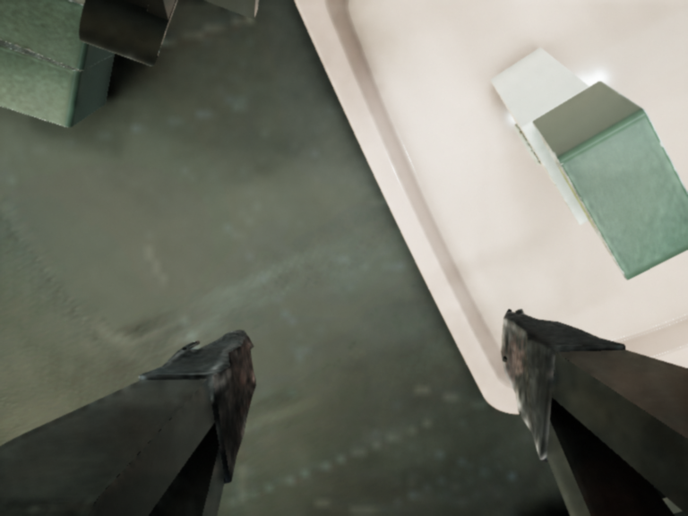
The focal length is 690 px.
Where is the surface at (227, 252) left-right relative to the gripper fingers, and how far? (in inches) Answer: 2.2 in left.
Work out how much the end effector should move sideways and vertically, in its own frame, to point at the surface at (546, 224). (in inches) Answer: 3.0 in right, then 1.5 in down.
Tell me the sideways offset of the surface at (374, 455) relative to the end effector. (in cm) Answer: 1.1 cm right.
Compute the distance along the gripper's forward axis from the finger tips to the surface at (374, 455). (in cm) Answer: Approximately 13.3 cm.
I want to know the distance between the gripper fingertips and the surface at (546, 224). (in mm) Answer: Approximately 155 mm.
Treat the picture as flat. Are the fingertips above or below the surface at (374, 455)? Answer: Above.
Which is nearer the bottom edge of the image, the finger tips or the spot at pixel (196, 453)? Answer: The spot at pixel (196, 453).
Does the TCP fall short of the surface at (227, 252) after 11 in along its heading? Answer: No.
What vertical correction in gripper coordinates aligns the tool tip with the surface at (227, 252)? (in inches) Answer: 2.3 in down.
